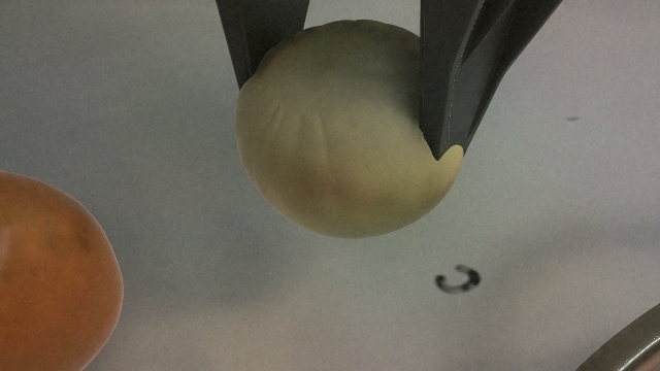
Prompt: Q: distance between the garlic bulb near (x=323, y=120) and the point at (x=265, y=64) in inches?
Response: 1.0 inches

Prompt: Compare the garlic bulb near (x=323, y=120) with the point at (x=510, y=109): which one is closer to the camera?
Response: the garlic bulb near (x=323, y=120)

Prompt: What's the distance from my viewpoint to the point at (x=117, y=100) in inches?
Response: 24.4 inches

Prompt: Estimate how far the point at (x=117, y=100) lies from the point at (x=510, y=109) in the physical scene. In inches, please.
Response: 4.3 inches

Prompt: how far away is the point at (x=20, y=208) from the camera in this shot
In inches, please.
Response: 19.7 inches

Prompt: what depth is the point at (x=81, y=129) at
In inches, please.
Response: 24.0 inches

Prompt: Tell me the distance from the viewpoint to the point at (x=301, y=251). In inches, please.
Response: 22.6 inches

Prompt: depth from camera for the point at (x=265, y=64)
In inches, please.
Response: 19.7 inches

